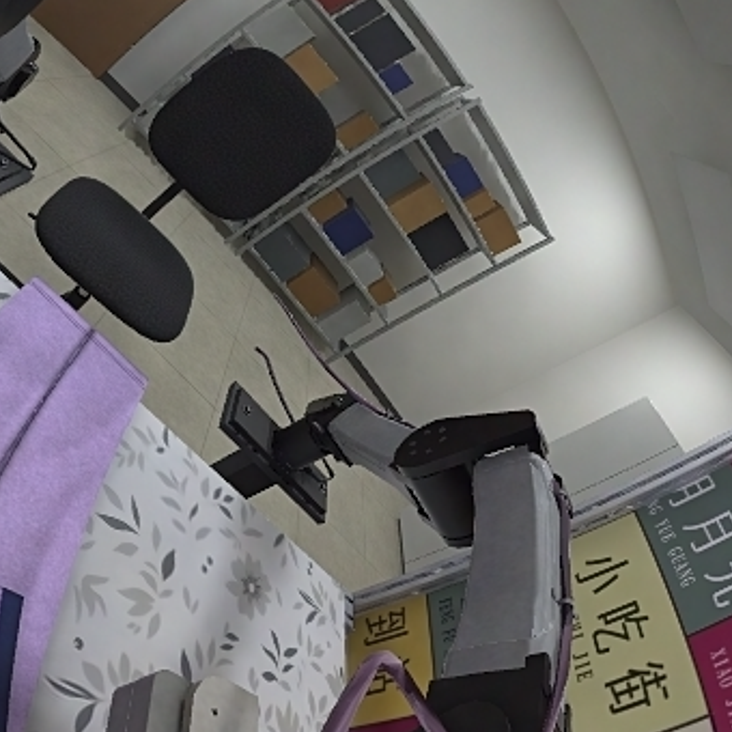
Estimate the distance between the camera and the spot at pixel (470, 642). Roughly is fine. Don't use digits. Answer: Twenty-two centimetres.
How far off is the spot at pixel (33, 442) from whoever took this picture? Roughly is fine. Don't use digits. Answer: Thirty-three centimetres.
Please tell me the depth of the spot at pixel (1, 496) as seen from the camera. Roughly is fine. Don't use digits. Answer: Twenty-eight centimetres.
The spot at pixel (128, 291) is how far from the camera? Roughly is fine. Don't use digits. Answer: One hundred four centimetres.
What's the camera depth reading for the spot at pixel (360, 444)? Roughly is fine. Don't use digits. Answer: Fifty-three centimetres.
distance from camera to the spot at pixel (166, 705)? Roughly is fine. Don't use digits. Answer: Twelve centimetres.
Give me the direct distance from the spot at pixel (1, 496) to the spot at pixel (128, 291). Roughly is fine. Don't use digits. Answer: Eighty-four centimetres.
